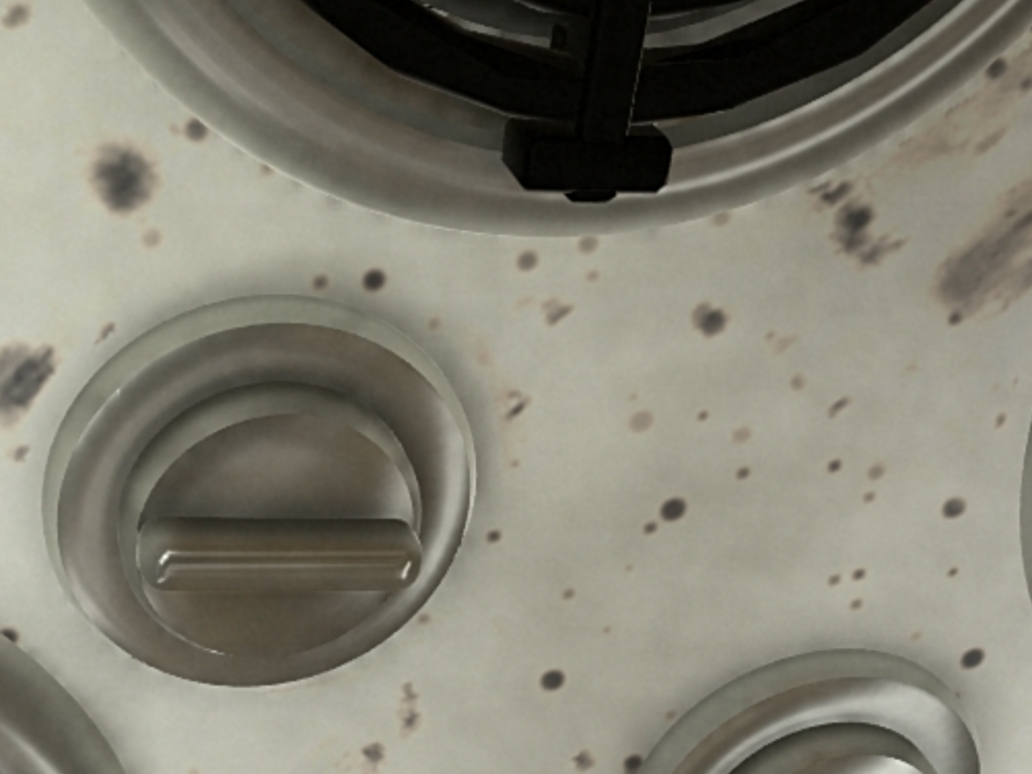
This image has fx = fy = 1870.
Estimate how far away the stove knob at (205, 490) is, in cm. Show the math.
Actual size ≈ 5.2 cm
Edge pixels: (41, 490), (475, 490)
Apparent size = 475 - 41 = 434 px
Depth = focal length × actual size / apparent size = 1870 × 5.2 / 434 = 22.4 cm
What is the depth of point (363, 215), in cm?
21.1
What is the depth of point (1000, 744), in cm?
26.9
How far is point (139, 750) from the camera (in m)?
0.244
